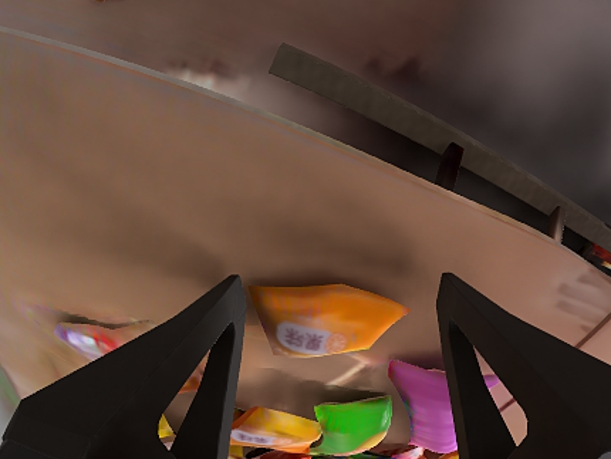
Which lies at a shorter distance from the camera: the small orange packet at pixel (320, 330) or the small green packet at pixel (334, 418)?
The small orange packet is closest.

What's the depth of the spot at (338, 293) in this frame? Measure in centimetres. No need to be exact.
That's 11 cm.

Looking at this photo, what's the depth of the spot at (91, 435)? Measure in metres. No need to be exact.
It's 0.04 m away.

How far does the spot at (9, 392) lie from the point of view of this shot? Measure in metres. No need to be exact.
0.47 m.

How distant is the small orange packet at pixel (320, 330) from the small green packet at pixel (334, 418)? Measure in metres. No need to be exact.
Best guess: 0.06 m.

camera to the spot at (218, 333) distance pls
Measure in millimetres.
I'd say 91 mm.

